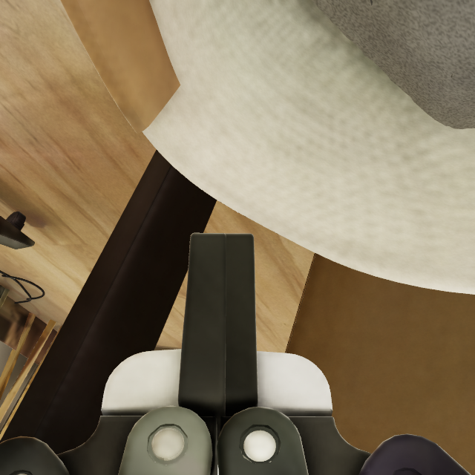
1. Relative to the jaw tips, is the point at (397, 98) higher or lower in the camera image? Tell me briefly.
The point at (397, 98) is higher in the camera image.
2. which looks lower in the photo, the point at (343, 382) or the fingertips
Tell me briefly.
The point at (343, 382) is lower in the photo.
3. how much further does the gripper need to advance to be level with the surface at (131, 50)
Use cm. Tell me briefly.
About 17 centimetres, forward only.
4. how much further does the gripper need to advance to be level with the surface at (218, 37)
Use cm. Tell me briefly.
About 24 centimetres, forward only.
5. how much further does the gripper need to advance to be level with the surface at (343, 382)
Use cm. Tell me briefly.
About 14 centimetres, forward only.
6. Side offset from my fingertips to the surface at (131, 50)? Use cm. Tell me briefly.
Just about 5 centimetres to the left.
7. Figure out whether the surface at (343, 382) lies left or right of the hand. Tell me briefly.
Right, no doubt.
